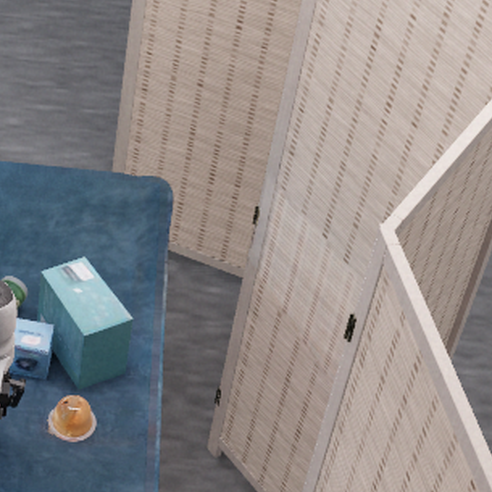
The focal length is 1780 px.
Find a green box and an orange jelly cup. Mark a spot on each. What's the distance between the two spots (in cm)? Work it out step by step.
Green box: at (89, 312), depth ≈ 328.4 cm
Orange jelly cup: at (68, 421), depth ≈ 327.2 cm
Offset across the image ≈ 20.5 cm
Depth offset = 328.4 − 327.2 = 1.2 cm
Distance = √(offset across the image² + depth offset²) = √(20.5² + 1.2²) = 20.5 cm
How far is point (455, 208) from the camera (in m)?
2.655
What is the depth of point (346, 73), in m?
3.167
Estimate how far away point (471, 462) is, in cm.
212.5
